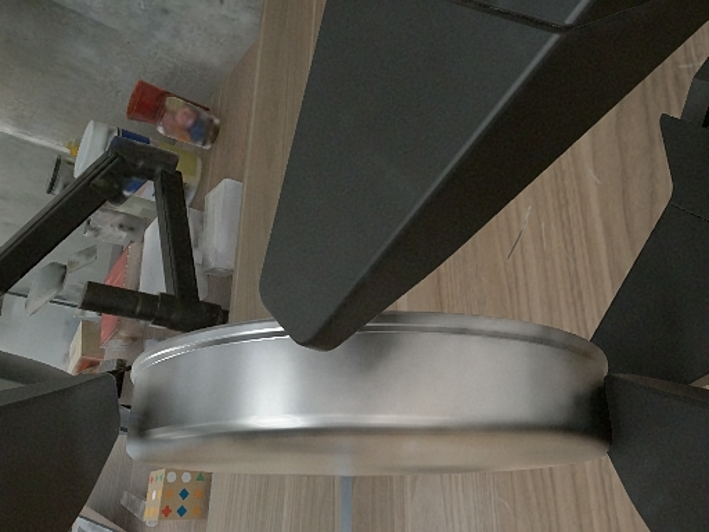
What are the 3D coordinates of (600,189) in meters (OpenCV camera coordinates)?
(0.145, -0.045, 0.358)

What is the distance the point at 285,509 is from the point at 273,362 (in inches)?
20.40

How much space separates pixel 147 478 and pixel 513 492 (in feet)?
2.546

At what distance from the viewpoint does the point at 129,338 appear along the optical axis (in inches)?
47.43

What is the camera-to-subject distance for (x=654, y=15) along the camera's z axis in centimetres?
4.1

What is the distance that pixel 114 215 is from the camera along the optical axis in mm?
1344

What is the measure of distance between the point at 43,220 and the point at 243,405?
88.8cm

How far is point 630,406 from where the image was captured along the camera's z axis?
0.283 feet

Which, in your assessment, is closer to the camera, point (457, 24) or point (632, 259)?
point (457, 24)

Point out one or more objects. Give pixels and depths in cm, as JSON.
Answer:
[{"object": "puzzle cube", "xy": [176, 488], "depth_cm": 75.7}, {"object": "multicoloured jar", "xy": [171, 119], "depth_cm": 105.9}, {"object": "jar lid", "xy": [191, 384], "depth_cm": 8.2}]

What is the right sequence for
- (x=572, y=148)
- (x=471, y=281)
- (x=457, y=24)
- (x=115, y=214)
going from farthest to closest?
(x=115, y=214) → (x=471, y=281) → (x=572, y=148) → (x=457, y=24)

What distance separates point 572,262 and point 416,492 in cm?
19.0

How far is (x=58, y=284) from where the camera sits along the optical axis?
1.500 m

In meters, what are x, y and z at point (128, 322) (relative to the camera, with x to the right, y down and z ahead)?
(-0.440, 0.109, 1.179)

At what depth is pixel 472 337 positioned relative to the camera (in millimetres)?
78

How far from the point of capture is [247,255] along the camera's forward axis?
76.6 cm

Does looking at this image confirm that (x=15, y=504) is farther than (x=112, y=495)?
No

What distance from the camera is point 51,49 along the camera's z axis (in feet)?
3.665
